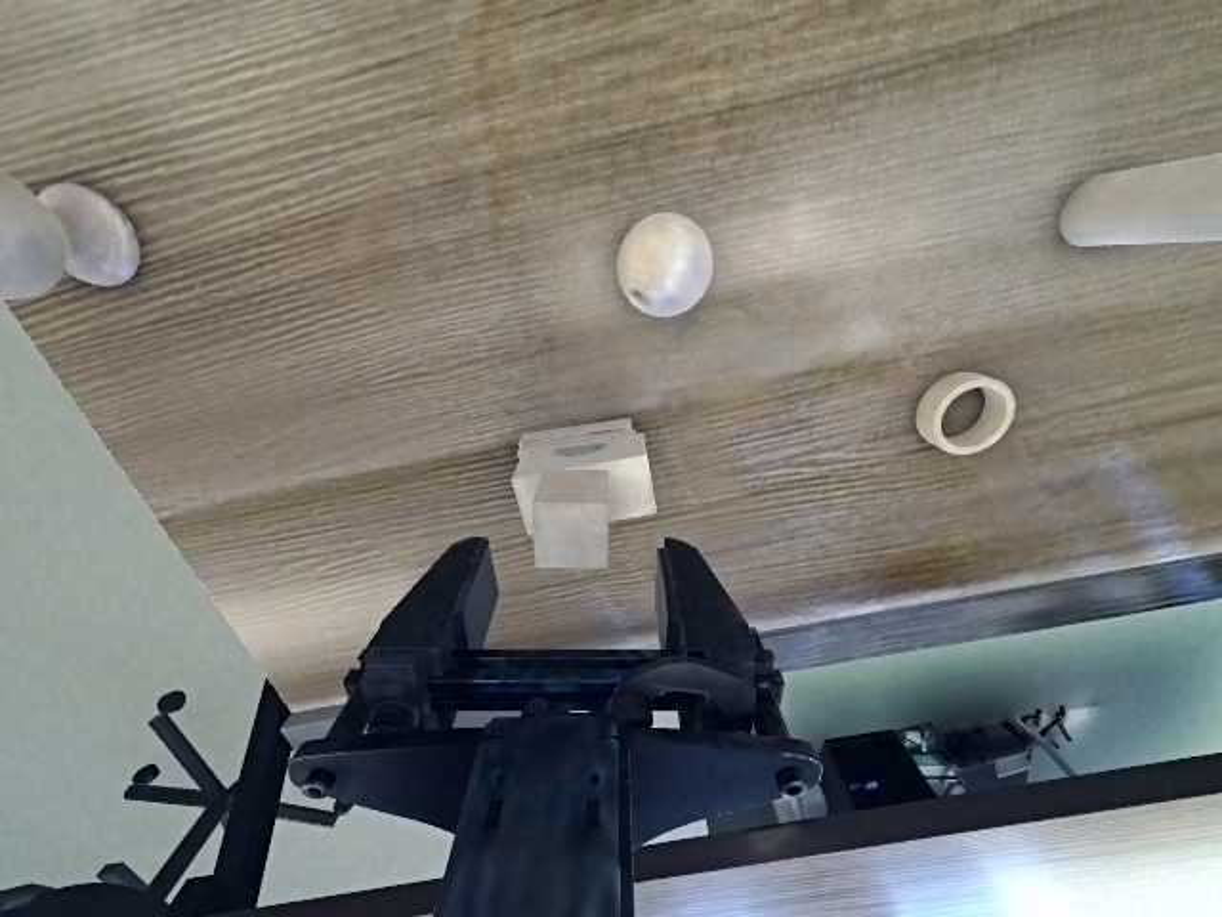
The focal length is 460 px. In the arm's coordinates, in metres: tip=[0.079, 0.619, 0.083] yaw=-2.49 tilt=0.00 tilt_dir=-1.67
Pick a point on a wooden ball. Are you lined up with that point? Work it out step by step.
Wooden ball: at (655, 251)
Going straight down, the gripper lands at: (581, 524)
Gap right in the picture ≈ 0.030 m
Gap up in the picture ≈ 0.097 m
Picture right, in the arm's axes = (cos(yaw), sin(yaw)) = (cos(-2.49), sin(-2.49)) = (-0.795, -0.606)
Picture up, in the arm's axes = (-sin(yaw), cos(yaw)) = (0.606, -0.795)
Move = gap right × picture right + gap up × picture up = 0.030 × (-0.795, -0.606) + 0.097 × (0.606, -0.795) = (0.035, -0.095) m
Goal = tip + move = (0.079, 0.619) + (0.035, -0.095) = (0.114, 0.524) m
Length of the move = √(0.035² + (-0.095)²) = 0.101 m
Lined up (within 0.02 m)? 0.101 ≥ 0.02, so no
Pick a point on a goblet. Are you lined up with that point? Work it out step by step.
Goblet: at (75, 241)
Going straight down, the gripper lands at: (581, 524)
Gap right in the picture ≈ -0.225 m
Gap up in the picture ≈ 0.102 m
Picture right, in the arm's axes = (cos(yaw), sin(yaw)) = (cos(-2.49), sin(-2.49)) = (-0.795, -0.606)
Picture up, in the arm's axes = (-sin(yaw), cos(yaw)) = (0.606, -0.795)
Move = gap right × picture right + gap up × picture up = -0.225 × (-0.795, -0.606) + 0.102 × (0.606, -0.795) = (0.241, 0.055) m
Goal = tip + move = (0.079, 0.619) + (0.241, 0.055) = (0.320, 0.674) m
Length of the move = √(0.241² + 0.055²) = 0.247 m
Lined up (within 0.02 m)? 0.247 ≥ 0.02, so no
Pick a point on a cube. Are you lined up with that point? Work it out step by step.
Cube: at (575, 501)
Going straight down, the gripper lands at: (581, 524)
Gap right in the picture ≈ -0.001 m
Gap up in the picture ≈ 0.010 m
Picture right, in the arm's axes = (cos(yaw), sin(yaw)) = (cos(-2.49), sin(-2.49)) = (-0.795, -0.606)
Picture up, in the arm's axes = (-sin(yaw), cos(yaw)) = (0.606, -0.795)
Move = gap right × picture right + gap up × picture up = -0.001 × (-0.795, -0.606) + 0.010 × (0.606, -0.795) = (0.007, -0.007) m
Goal = tip + move = (0.079, 0.619) + (0.007, -0.007) = (0.086, 0.612) m
Length of the move = √(0.007² + (-0.007)²) = 0.010 m
Lined up (within 0.02 m)? 0.010 < 0.02, so yes
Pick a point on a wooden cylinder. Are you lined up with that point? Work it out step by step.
Wooden cylinder: at (1137, 193)
Going straight down, the gripper lands at: (581, 524)
Gap right in the picture ≈ 0.223 m
Gap up in the picture ≈ 0.118 m
Picture right, in the arm's axes = (cos(yaw), sin(yaw)) = (cos(-2.49), sin(-2.49)) = (-0.795, -0.606)
Picture up, in the arm's axes = (-sin(yaw), cos(yaw)) = (0.606, -0.795)
Move = gap right × picture right + gap up × picture up = 0.223 × (-0.795, -0.606) + 0.118 × (0.606, -0.795) = (-0.106, -0.229) m
Goal = tip + move = (0.079, 0.619) + (-0.106, -0.229) = (-0.027, 0.390) m
Length of the move = √((-0.106)² + (-0.229)²) = 0.252 m
Lined up (within 0.02 m)? 0.252 ≥ 0.02, so no
